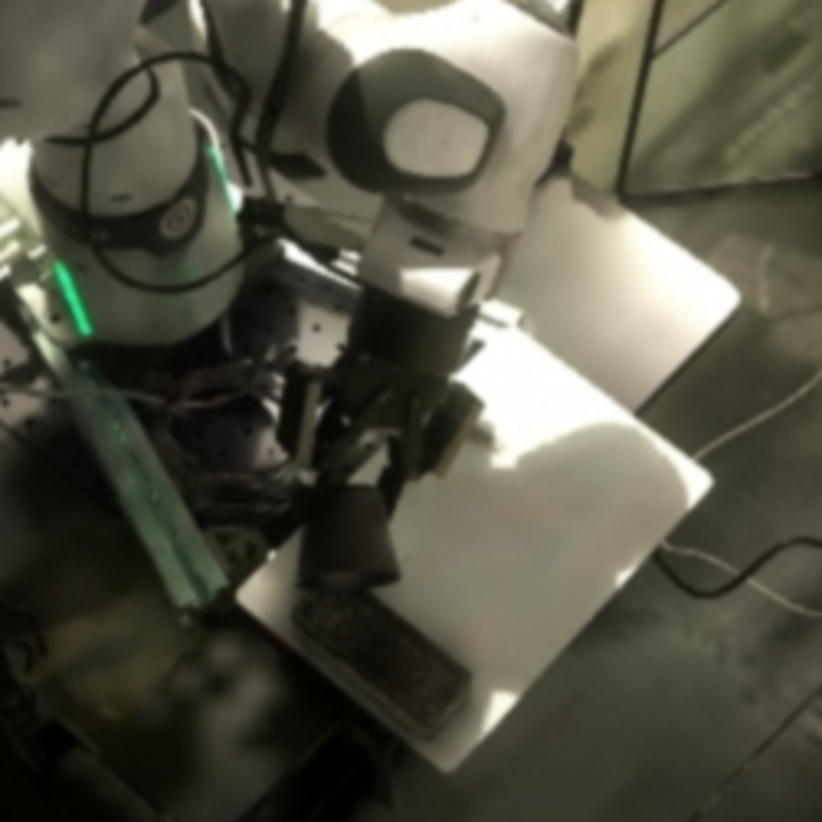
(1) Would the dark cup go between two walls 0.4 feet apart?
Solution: Yes
